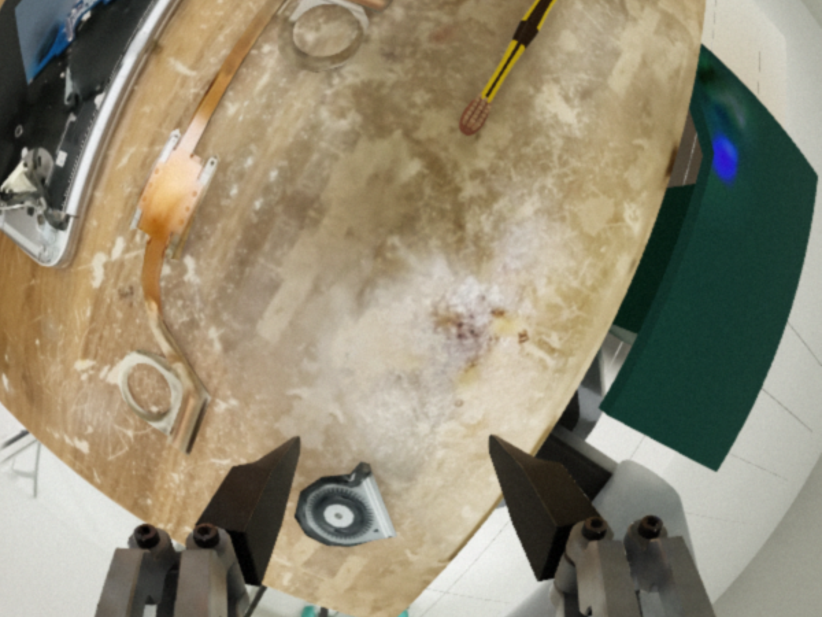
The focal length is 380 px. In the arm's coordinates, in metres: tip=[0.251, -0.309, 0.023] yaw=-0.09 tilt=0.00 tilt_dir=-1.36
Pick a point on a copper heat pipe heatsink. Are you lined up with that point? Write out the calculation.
Copper heat pipe heatsink: at (176, 209)
Where the gripper would land: (391, 383)
Offset right in the picture: about -0.109 m
Offset up in the picture: about 0.088 m
Picture right, in the arm's axes = (cos(yaw), sin(yaw)) = (cos(-0.09), sin(-0.09)) = (0.996, -0.090)
Picture up, in the arm's axes = (-sin(yaw), cos(yaw)) = (0.090, 0.996)
Move = offset right * picture right + offset up * picture up = -0.109 * (0.996, -0.090) + 0.088 * (0.090, 0.996) = (-0.101, 0.097) m
Target = tip + move = (0.251, -0.309) + (-0.101, 0.097) = (0.150, -0.212) m
Distance to move = sqrt((-0.101)^2 + 0.097^2) = 0.140 m
Lined up (within 0.02 m)? 0.140 >= 0.02, so no
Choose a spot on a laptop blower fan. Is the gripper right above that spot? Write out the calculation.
Laptop blower fan: at (348, 517)
Where the gripper would land: (391, 383)
Offset right in the picture: about -0.024 m
Offset up in the picture: about -0.082 m
Picture right, in the arm's axes = (cos(yaw), sin(yaw)) = (cos(-0.09), sin(-0.09)) = (0.996, -0.090)
Picture up, in the arm's axes = (-sin(yaw), cos(yaw)) = (0.090, 0.996)
Move = offset right * picture right + offset up * picture up = -0.024 * (0.996, -0.090) + (-0.082) * (0.090, 0.996) = (-0.031, -0.080) m
Target = tip + move = (0.251, -0.309) + (-0.031, -0.080) = (0.220, -0.389) m
Distance to move = sqrt((-0.031)^2 + (-0.080)^2) = 0.086 m
Lined up (within 0.02 m)? 0.086 >= 0.02, so no
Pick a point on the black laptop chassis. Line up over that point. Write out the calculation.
Black laptop chassis: at (54, 115)
Where the gripper would land: (391, 383)
Offset right in the picture: about -0.207 m
Offset up in the picture: about 0.153 m
Picture right, in the arm's axes = (cos(yaw), sin(yaw)) = (cos(-0.09), sin(-0.09)) = (0.996, -0.090)
Picture up, in the arm's axes = (-sin(yaw), cos(yaw)) = (0.090, 0.996)
Move = offset right * picture right + offset up * picture up = -0.207 * (0.996, -0.090) + 0.153 * (0.090, 0.996) = (-0.192, 0.171) m
Target = tip + move = (0.251, -0.309) + (-0.192, 0.171) = (0.059, -0.138) m
Distance to move = sqrt((-0.192)^2 + 0.171^2) = 0.257 m
Lined up to begin with (within 0.02 m)? 0.257 >= 0.02, so no
